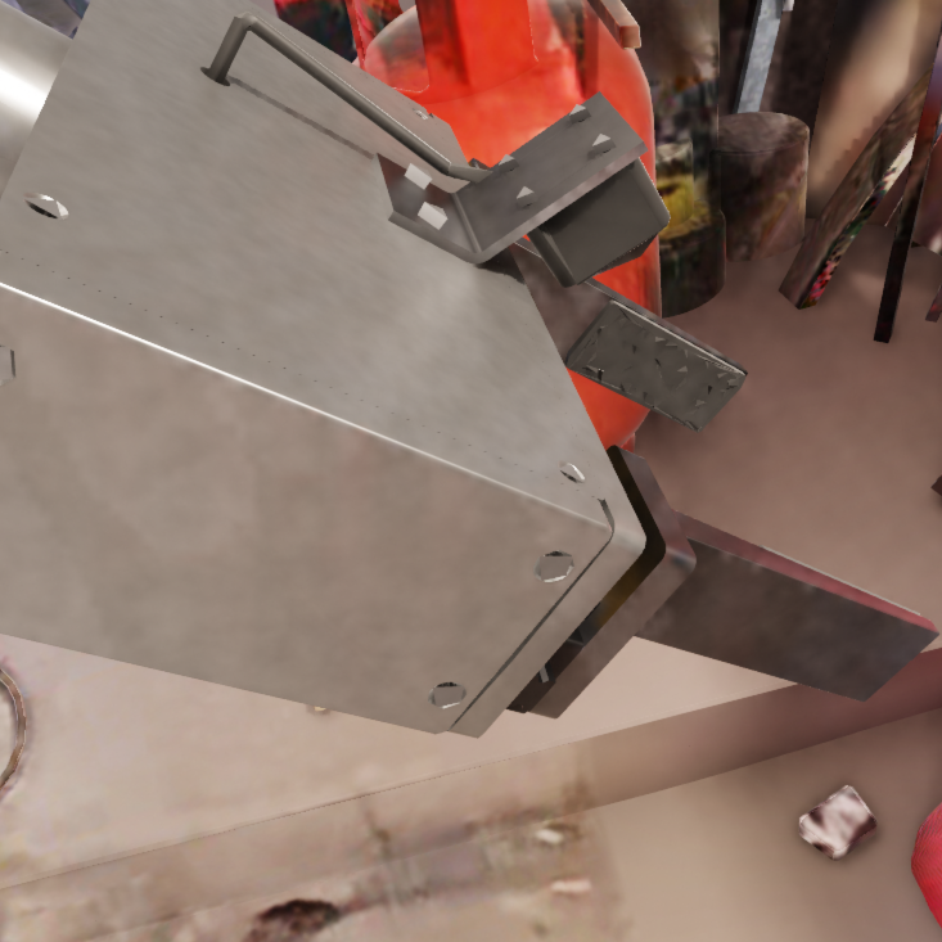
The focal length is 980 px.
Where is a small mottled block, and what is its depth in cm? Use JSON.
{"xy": [824, 824], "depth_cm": 82.0}
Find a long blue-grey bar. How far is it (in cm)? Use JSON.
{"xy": [760, 46], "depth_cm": 143.8}
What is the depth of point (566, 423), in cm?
14.4
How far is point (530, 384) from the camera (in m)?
0.147
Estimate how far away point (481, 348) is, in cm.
14.6
